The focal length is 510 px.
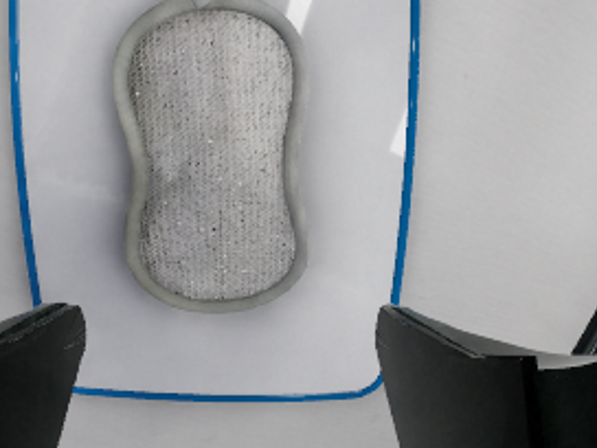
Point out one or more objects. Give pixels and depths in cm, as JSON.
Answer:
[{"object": "grey dish sponge", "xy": [233, 178], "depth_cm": 23.5}]

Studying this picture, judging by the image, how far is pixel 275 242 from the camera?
0.248 metres

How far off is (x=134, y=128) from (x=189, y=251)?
6.5 cm

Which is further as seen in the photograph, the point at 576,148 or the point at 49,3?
the point at 576,148

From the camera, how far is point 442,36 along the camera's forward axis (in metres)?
0.247

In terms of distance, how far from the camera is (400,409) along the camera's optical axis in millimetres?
124

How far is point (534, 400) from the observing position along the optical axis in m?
0.067

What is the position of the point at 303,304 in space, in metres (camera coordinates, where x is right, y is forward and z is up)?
(0.003, 0.280, -0.044)

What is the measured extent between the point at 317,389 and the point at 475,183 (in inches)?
6.02

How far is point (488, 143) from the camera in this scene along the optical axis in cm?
26.9

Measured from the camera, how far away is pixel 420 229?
280 mm

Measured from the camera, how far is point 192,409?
0.301 meters

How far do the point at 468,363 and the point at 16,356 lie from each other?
0.295ft

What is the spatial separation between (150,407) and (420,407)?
9.27 inches

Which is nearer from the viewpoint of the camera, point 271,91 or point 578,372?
point 578,372

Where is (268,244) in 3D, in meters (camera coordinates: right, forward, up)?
(-0.014, 0.248, -0.010)

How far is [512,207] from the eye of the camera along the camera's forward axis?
283 millimetres
